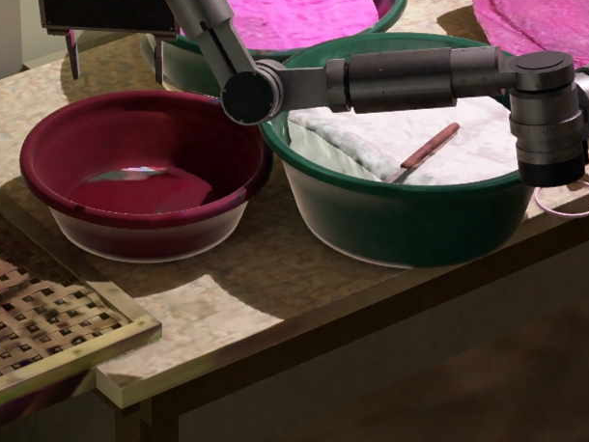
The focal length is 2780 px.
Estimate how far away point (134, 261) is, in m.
3.37
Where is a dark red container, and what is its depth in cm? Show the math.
Pixel: (105, 191)
Opposite edges: (21, 176), (270, 176)
Size in pixels = 270 - 21 = 249 px
Actual size ≈ 30.1 cm
Depth = focal length * actual size / size in pixels = 2780 * 30.1 / 249 = 336.1 cm
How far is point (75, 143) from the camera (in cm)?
351.2
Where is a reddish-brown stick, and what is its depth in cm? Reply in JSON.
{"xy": [445, 135], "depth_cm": 344.2}
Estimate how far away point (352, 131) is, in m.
3.45
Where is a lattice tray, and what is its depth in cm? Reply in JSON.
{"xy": [43, 244], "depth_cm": 336.4}
